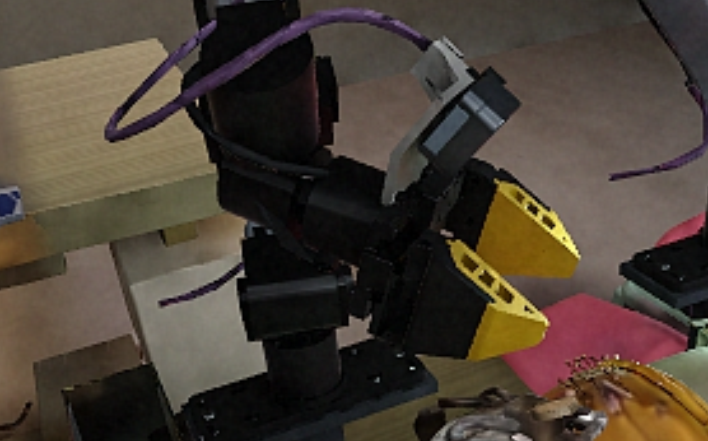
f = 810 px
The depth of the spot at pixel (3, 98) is 142.6 centimetres.
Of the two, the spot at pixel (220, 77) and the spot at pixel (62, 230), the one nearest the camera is the spot at pixel (220, 77).
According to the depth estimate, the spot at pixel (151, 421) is 100.6 centimetres from the camera.
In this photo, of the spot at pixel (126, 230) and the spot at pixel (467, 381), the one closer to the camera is the spot at pixel (126, 230).
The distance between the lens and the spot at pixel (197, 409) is 66.5 centimetres.
